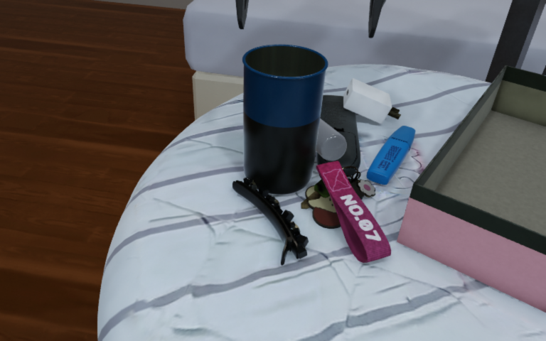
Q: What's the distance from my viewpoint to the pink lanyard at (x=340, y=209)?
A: ~37.1 centimetres
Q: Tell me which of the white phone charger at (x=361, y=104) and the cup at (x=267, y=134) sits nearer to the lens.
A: the cup
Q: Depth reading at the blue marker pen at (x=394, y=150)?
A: ~45.2 centimetres
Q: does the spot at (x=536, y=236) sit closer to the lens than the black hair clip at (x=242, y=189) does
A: yes
